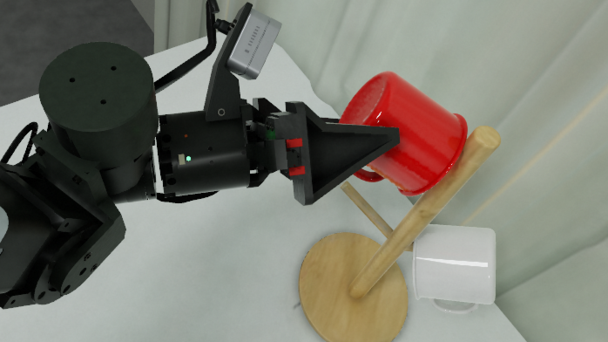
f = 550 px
the wooden mug tree near (x=354, y=308) vs the white mug near (x=435, y=256), which is further away
Answer: The wooden mug tree sits farther back.
Which object lies further away from the lens, point (x=69, y=12) or point (x=562, y=203)?
Answer: My answer is point (x=69, y=12).
Tell me if point (x=604, y=107) is nearer to the camera than 11 inches. (Y/N)
Answer: N
closer one? point (x=190, y=158) / point (x=57, y=59)
Answer: Looks like point (x=57, y=59).
Point (x=435, y=300): how much farther than point (x=88, y=84) (inches)?
Answer: Point (x=435, y=300) is 10 inches farther back.
What is the distance between the white mug near (x=435, y=256) and the wooden mug tree near (x=354, y=308), measured point to point (inches)?
Answer: Around 6 inches.
What distance separates point (x=190, y=158) from point (x=604, y=107) (inches)?
Answer: I'd say 14 inches.
